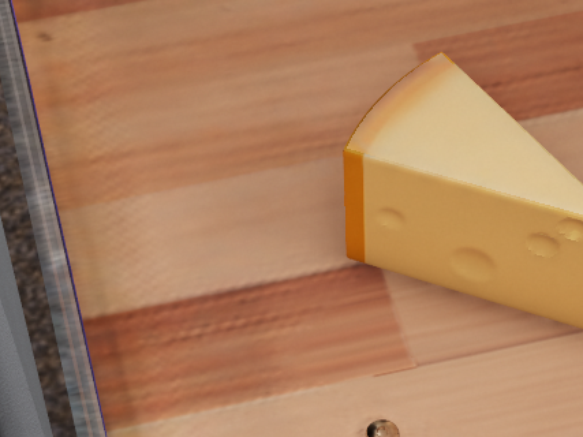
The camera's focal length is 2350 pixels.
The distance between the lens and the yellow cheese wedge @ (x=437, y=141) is forty-eight centimetres.
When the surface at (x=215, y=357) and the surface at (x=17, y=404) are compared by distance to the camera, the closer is the surface at (x=215, y=357).
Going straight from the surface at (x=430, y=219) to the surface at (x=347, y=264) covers three centimetres.
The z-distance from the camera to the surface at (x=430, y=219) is forty-eight centimetres.
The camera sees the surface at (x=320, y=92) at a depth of fifty-four centimetres.
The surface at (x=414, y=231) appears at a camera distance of forty-nine centimetres.
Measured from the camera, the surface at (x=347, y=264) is fifty centimetres away.
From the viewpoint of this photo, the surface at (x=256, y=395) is forty-eight centimetres away.
